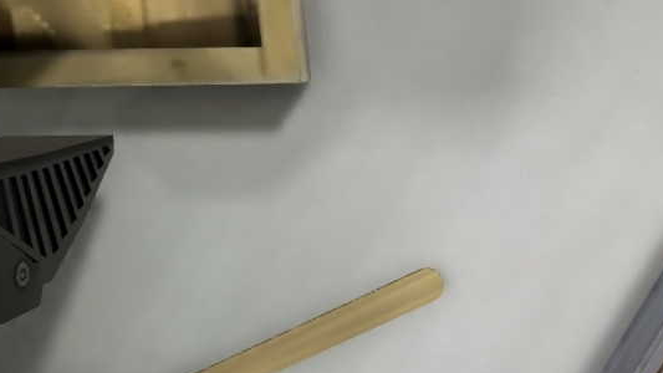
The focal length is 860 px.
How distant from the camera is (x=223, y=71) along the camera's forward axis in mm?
208

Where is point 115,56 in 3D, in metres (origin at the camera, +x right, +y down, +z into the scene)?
(-0.053, -0.032, 0.210)

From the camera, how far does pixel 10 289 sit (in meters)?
0.156

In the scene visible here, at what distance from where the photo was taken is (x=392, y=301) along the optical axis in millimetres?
239

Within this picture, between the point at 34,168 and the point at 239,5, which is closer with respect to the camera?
the point at 34,168

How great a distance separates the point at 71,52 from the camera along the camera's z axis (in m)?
0.211

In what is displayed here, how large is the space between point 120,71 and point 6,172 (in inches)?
2.41

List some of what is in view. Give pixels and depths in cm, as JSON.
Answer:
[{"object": "grey plastic stick tray", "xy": [621, 372], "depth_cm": 22.0}]

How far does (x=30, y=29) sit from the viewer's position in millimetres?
236

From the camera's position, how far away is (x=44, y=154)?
0.169 m

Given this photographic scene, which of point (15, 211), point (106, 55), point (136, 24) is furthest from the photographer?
point (136, 24)

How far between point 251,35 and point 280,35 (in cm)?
2.7

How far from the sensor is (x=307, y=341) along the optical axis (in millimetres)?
243

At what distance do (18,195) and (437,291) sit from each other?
120 millimetres

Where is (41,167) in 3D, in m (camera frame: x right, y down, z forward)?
(-0.057, -0.004, 0.168)

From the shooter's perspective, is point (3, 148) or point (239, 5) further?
point (239, 5)

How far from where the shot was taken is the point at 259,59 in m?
0.207
